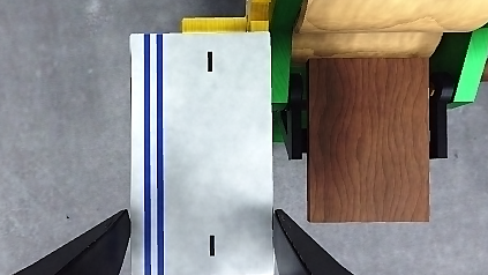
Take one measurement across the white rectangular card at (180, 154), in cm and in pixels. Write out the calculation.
Physical size ≈ 5.5 cm
Edges: (130, 155), (272, 153)
Size in pixels = sqrt((272 - 130)^2 + (155 - 153)^2) = 142 px
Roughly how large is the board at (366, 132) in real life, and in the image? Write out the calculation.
Physical size ≈ 9.3 cm
Edges: (366, 58), (366, 222)
Size in pixels = 222 - 58 = 164 px
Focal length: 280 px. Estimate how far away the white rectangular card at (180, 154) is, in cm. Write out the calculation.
Distance = focal length * physical size / size in pixels = 280 * 5.5 / 142 = 10.8 cm
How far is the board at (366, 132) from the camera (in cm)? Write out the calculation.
Distance = focal length * physical size / size in pixels = 280 * 9.3 / 164 = 15.9 cm
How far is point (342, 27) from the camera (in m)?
0.134
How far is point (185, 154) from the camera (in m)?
0.109
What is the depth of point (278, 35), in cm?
14.4
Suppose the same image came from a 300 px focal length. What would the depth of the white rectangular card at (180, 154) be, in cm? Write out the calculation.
Distance = focal length * physical size / size in pixels = 300 * 5.5 / 142 = 11.6 cm
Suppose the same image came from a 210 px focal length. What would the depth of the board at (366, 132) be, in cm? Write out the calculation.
Distance = focal length * physical size / size in pixels = 210 * 9.3 / 164 = 11.9 cm
